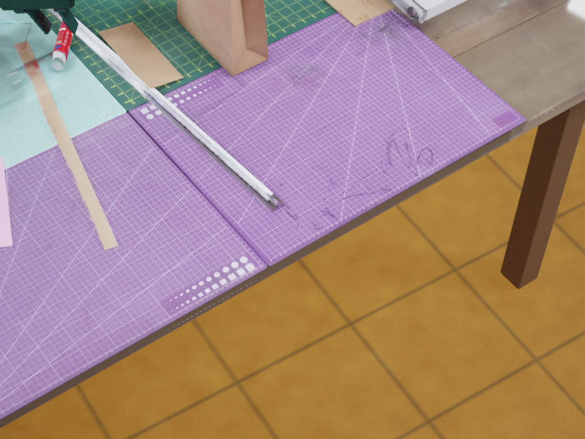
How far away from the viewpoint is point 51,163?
6.927ft

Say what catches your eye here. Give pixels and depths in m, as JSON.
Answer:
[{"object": "long narrow cardboard strip", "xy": [89, 203], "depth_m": 2.050}, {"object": "brown cardboard rectangle", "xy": [133, 48], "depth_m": 2.305}, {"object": "purple cutting mat", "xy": [318, 112], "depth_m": 2.214}, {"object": "long metal ruler", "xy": [186, 124], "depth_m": 2.178}]

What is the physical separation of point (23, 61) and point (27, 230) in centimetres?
42.7

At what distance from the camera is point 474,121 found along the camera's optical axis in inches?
86.97

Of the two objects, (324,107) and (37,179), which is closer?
(37,179)

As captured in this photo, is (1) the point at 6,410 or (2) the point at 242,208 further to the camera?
(2) the point at 242,208

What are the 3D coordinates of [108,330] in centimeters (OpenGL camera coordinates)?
(-29.3, -17.7, -188.2)

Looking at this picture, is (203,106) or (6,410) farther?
(203,106)

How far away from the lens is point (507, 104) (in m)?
2.241

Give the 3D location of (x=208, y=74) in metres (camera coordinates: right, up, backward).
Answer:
(-0.162, 0.281, -2.274)

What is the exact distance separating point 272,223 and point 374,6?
2.025 feet

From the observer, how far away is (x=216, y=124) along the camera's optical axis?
7.171 ft

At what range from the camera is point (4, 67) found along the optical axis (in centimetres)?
227.1

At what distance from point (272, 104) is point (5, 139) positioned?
497 millimetres

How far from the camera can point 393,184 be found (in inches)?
82.75

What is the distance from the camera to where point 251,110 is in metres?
2.213

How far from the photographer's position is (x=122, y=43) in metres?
2.314

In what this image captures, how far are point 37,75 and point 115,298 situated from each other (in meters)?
0.562
